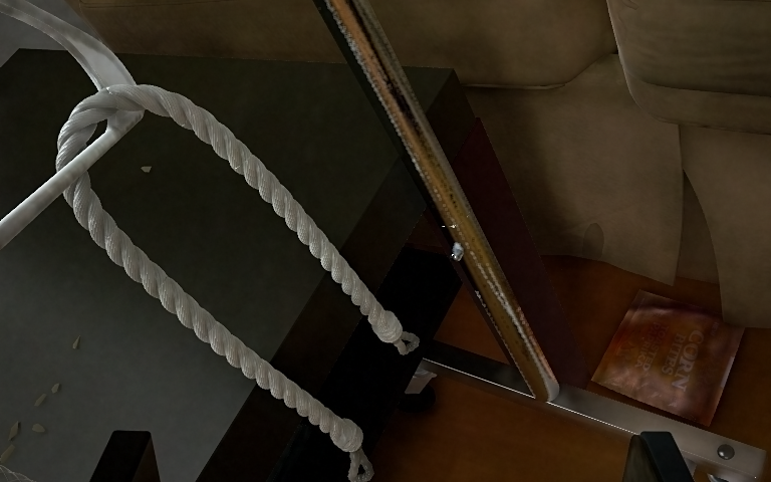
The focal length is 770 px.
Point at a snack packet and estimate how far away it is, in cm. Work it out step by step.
Position in the image: (692, 354)
Opposite edges: (616, 333), (728, 375)
Span in the image = sqrt((728 - 616)**2 + (375 - 333)**2) = 120 px
Real span ~ 12.0 cm
Depth = focal length * real span / span in the image = 770 * 12.0 / 120 = 77.0 cm
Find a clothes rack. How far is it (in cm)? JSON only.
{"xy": [419, 141], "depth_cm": 45.1}
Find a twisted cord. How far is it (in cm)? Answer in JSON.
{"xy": [94, 110], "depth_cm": 33.1}
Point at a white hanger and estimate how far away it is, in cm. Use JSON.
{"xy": [96, 56], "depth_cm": 35.8}
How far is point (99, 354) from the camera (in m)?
0.476
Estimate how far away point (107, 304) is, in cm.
50.3
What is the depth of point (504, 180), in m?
0.592
